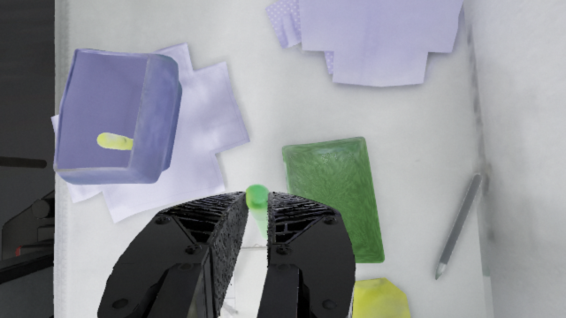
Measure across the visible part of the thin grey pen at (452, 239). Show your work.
Real size ≈ 12.8 cm
Edges: (436, 279), (479, 174)
Size in pixels = √((479 − 436)² + (279 − 174)²) = 113 px
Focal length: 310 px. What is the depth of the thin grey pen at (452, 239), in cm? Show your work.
Depth = focal length × real size ÷ size in pixels = 310 × 12.8 ÷ 113 = 35.1 cm
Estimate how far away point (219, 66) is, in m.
0.377
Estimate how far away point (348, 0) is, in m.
0.370
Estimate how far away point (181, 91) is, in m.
0.370
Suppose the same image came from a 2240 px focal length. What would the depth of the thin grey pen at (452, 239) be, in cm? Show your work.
Depth = focal length × real size ÷ size in pixels = 2240 × 12.8 ÷ 113 = 253.7 cm
